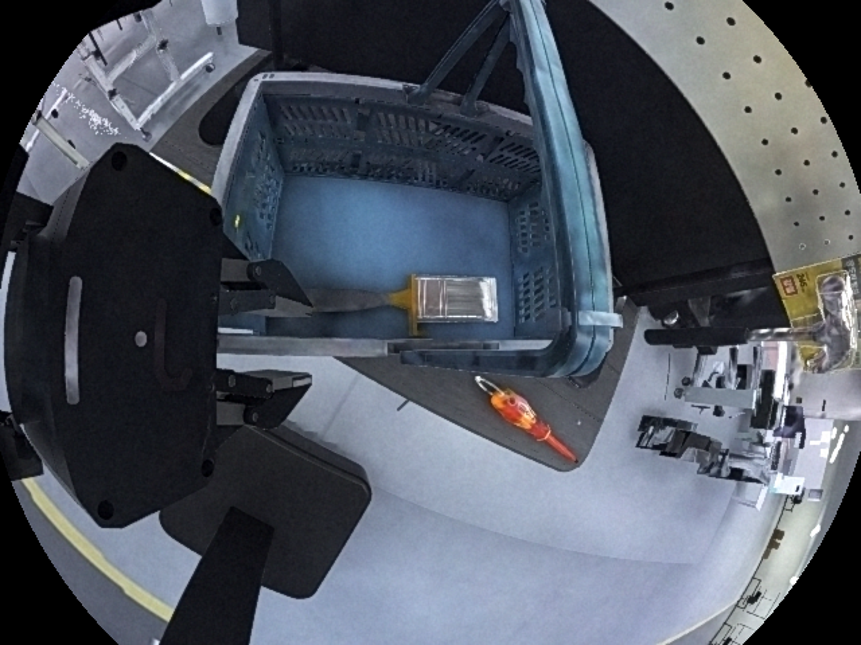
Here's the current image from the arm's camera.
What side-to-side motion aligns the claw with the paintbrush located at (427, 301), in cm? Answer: right: 6.1 centimetres
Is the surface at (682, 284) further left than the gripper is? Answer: no
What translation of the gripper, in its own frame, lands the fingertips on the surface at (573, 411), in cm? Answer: right: 25.8 centimetres, down: 9.6 centimetres, forward: 26.6 centimetres
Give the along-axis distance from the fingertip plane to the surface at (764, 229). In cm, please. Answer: 1.6 centimetres
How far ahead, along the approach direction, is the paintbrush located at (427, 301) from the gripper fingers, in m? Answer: 0.163 metres
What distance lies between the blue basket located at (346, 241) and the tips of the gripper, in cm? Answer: 18.3 centimetres
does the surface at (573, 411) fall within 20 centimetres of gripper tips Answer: no
